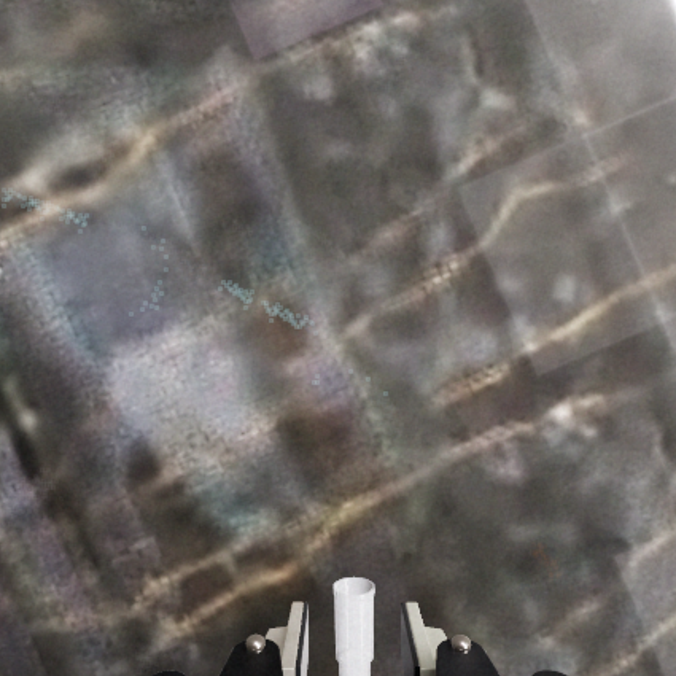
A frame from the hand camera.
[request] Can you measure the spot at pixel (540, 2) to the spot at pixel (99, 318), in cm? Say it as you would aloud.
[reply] Nineteen centimetres.
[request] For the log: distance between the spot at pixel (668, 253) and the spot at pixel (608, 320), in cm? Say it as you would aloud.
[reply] Three centimetres.
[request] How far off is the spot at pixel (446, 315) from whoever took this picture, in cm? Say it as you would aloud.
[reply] Twenty-two centimetres.
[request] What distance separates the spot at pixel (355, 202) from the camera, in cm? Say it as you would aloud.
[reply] Twenty-two centimetres.
